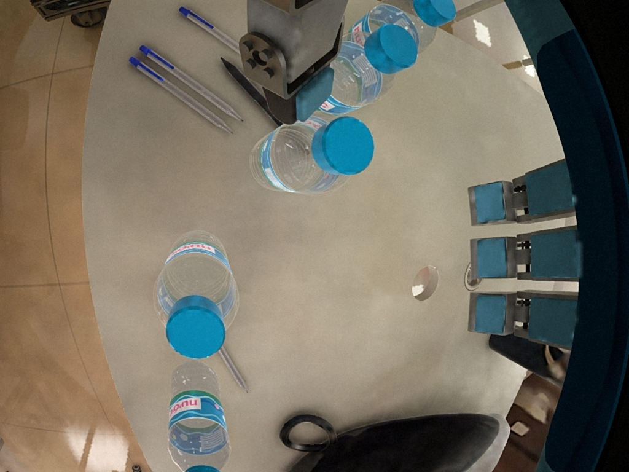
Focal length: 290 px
> Is the camera closer to point <195, 318> than to the black pen at <237, 76>?
yep
> Is the camera closer to point <180, 334> than to point <594, 330>?
nope
> Is the camera closer to point <539, 326> than to point <483, 438>?
yep
> Report the point-to-point distance between the black pen at <237, 76> and point <558, 251>. (Unit: cm) Digits only.
29.6
> i need the depth for point <569, 210>
(Unit: cm) Digits only.
10.0
